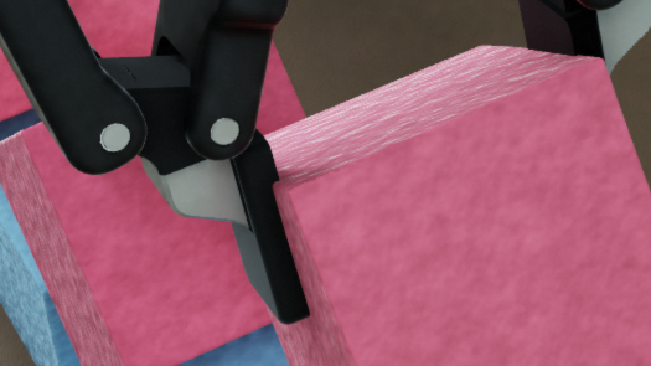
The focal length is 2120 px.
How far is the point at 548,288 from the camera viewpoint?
0.371 metres

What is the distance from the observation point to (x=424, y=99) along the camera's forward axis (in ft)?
1.278

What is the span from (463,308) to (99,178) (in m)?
0.129

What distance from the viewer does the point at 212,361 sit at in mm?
510

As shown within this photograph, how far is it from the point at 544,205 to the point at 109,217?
0.132 metres

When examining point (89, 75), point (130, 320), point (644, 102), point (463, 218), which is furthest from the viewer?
point (644, 102)

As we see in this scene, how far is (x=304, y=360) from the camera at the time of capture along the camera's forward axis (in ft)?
1.329

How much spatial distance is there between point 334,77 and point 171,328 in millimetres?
199

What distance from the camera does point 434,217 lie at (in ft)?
1.192

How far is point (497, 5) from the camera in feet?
2.210

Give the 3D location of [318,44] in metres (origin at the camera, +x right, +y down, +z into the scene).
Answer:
(-0.002, -0.044, 0.666)

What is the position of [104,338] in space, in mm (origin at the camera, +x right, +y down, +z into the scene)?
(-50, 35, 477)

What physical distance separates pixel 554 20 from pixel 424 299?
0.190 ft

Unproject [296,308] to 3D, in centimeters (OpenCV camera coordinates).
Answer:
(-0.5, 2.2, 37.8)

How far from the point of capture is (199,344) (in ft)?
1.553

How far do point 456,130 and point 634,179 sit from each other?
35 millimetres

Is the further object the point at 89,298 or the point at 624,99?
the point at 624,99

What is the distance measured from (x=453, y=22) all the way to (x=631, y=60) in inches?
2.27

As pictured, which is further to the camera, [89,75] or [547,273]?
[547,273]

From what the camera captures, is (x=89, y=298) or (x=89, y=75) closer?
(x=89, y=75)

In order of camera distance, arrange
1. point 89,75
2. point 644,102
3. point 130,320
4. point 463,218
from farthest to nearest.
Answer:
point 644,102, point 130,320, point 463,218, point 89,75

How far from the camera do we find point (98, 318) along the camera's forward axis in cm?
47.3

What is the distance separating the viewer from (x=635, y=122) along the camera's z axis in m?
0.638
